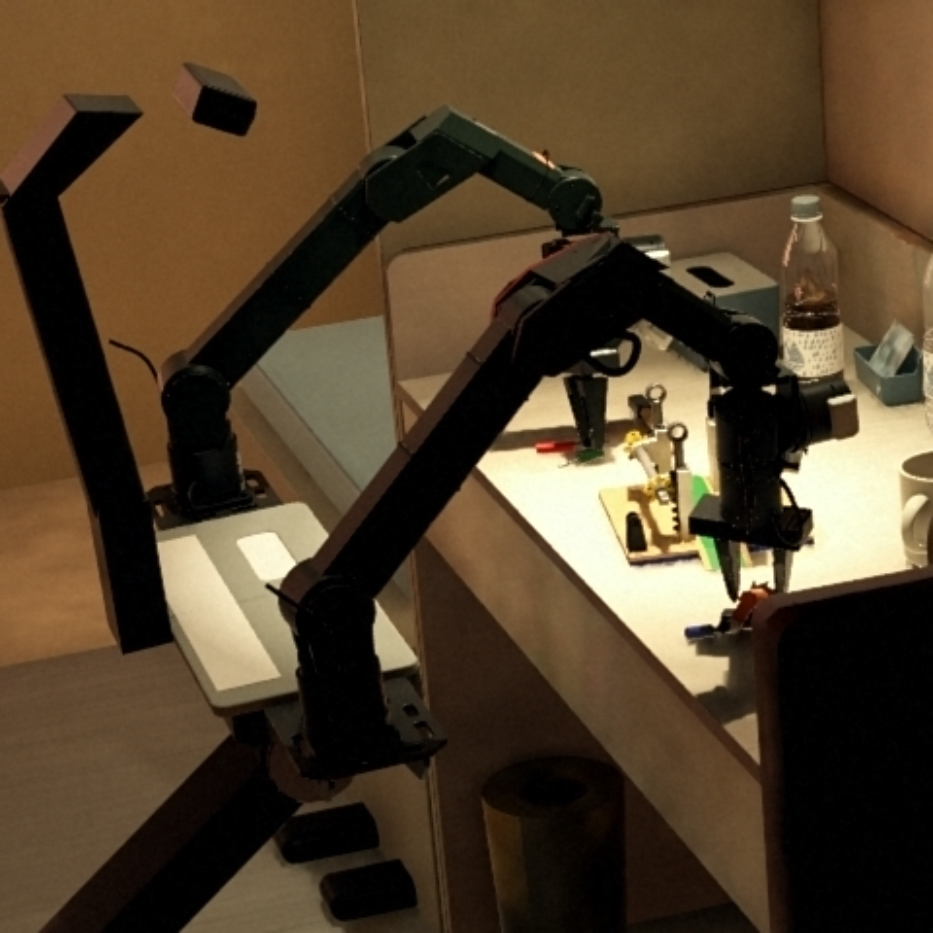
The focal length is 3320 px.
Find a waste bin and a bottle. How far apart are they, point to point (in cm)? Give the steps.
Waste bin: pixel (556, 823), depth ≈ 385.2 cm
Bottle: pixel (815, 335), depth ≈ 356.8 cm
Difference in the image plane ≈ 61.9 cm
Depth difference = 385.2 − 356.8 = 28.4 cm
Total distance = √(difference in the image plane² + depth difference²) = √(61.9² + 28.4²) = 68.1 cm
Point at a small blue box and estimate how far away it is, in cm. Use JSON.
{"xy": [910, 366], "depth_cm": 363.0}
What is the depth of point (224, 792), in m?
3.203
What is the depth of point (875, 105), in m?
3.734
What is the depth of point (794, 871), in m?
2.744
